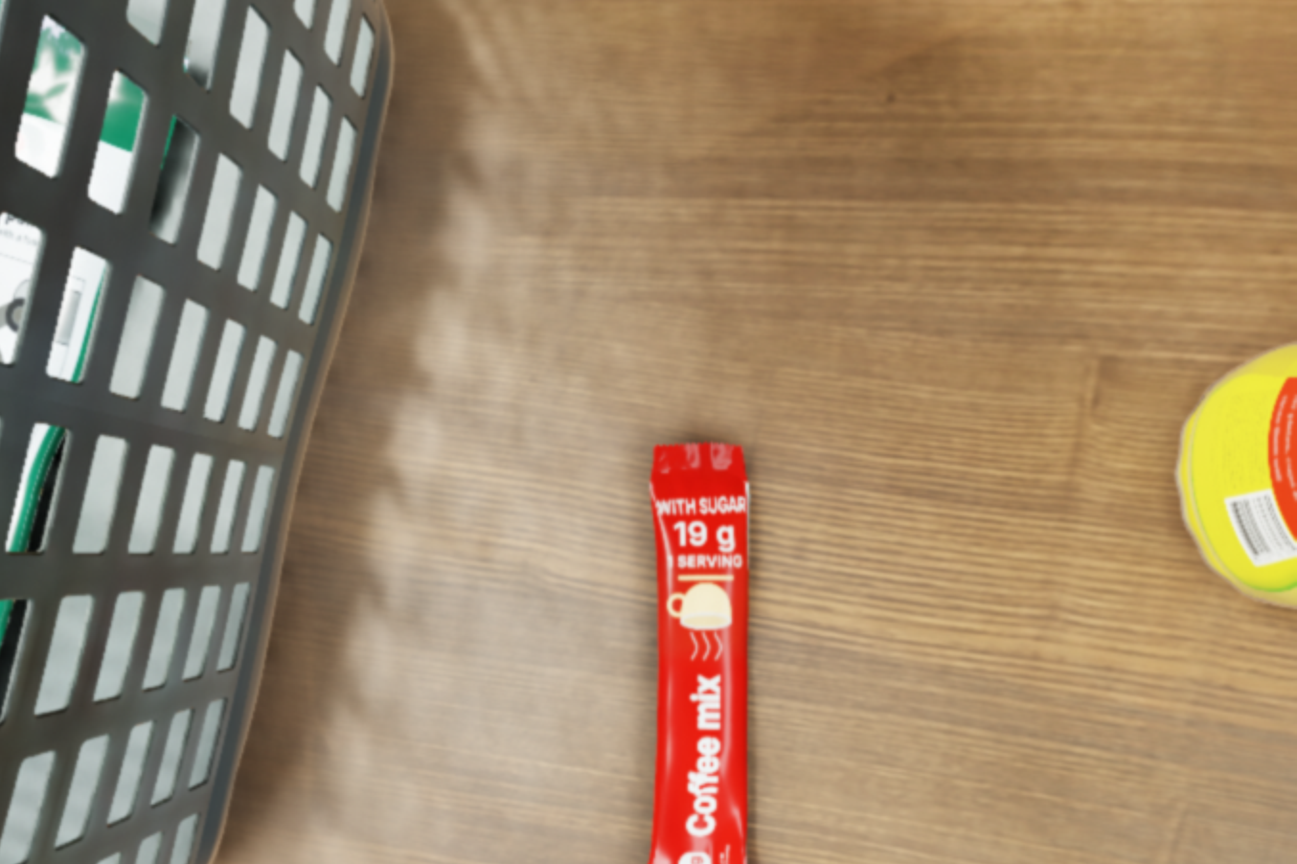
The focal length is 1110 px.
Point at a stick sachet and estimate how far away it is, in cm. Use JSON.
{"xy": [711, 727], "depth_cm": 34.7}
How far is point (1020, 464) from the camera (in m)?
0.34
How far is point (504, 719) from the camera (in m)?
0.37
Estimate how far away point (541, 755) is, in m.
0.37
